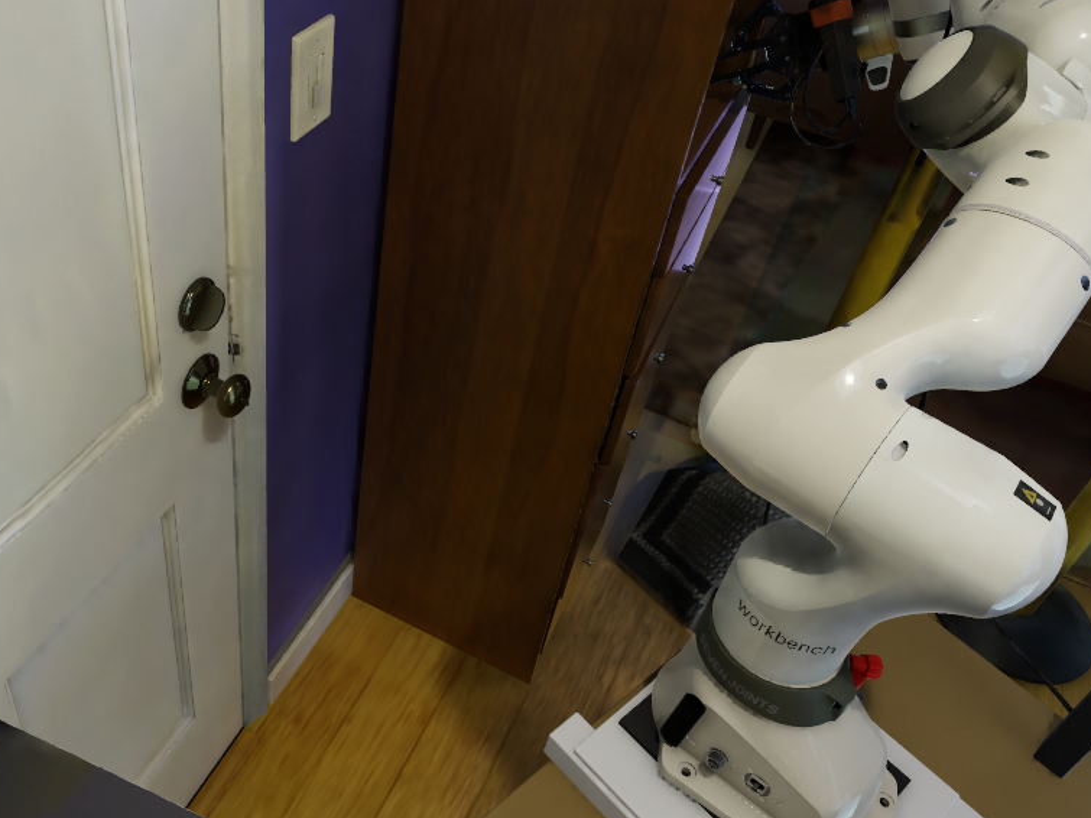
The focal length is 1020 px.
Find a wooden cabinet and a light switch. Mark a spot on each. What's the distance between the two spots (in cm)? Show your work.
Wooden cabinet: pixel (529, 216), depth ~ 134.5 cm
Light switch: pixel (312, 42), depth ~ 110.9 cm
Gap across the image ~ 29.9 cm
Depth gap = 134.5 - 110.9 = 23.6 cm
Distance = sqrt(gap across the image**2 + depth gap**2) = sqrt(29.9**2 + 23.6**2) = 38.1 cm
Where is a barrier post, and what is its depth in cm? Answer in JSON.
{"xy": [1038, 630], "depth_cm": 214.4}
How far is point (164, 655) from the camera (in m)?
1.415
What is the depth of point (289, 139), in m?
1.160
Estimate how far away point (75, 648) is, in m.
1.179
